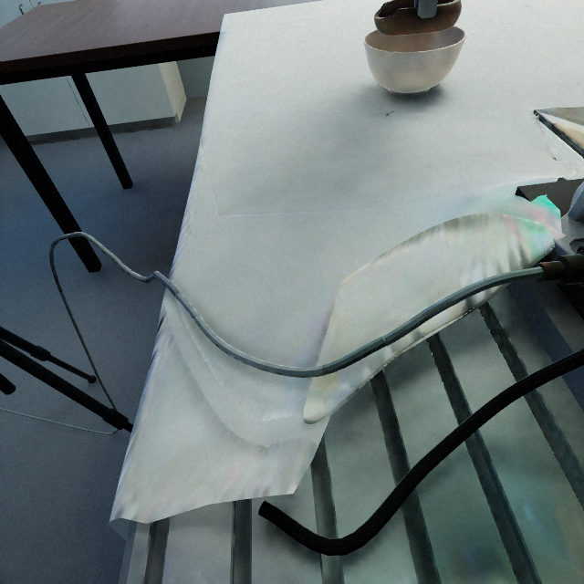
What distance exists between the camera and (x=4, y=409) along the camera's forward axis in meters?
1.13

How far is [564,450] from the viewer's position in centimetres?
20.8

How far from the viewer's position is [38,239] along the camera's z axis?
1.70 metres

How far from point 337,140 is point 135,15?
3.517ft

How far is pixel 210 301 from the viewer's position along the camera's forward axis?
0.29 metres

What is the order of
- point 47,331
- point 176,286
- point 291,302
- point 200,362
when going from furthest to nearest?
1. point 47,331
2. point 176,286
3. point 291,302
4. point 200,362

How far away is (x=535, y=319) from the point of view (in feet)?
0.80

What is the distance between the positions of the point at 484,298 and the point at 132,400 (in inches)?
42.51

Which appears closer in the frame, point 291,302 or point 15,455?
point 291,302

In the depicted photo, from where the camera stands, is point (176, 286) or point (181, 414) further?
point (176, 286)

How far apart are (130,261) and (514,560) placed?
1.55m

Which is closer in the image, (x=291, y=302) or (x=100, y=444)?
(x=291, y=302)

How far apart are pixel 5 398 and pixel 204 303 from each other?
119.0cm

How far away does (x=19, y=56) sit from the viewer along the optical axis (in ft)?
3.19

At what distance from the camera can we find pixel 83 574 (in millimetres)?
834

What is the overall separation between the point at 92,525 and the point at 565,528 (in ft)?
3.31

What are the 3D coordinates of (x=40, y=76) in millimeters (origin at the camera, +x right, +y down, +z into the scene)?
(-647, -556, 1035)

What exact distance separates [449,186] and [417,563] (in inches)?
11.35

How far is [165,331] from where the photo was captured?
10.90 inches

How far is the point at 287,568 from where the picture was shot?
0.579 feet

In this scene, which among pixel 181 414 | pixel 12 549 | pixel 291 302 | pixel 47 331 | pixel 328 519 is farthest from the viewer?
pixel 47 331

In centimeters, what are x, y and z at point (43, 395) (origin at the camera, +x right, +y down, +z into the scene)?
(-71.2, 29.7, 115.1)

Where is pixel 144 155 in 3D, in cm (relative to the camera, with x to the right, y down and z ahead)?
(-78.3, -72.5, 213.6)
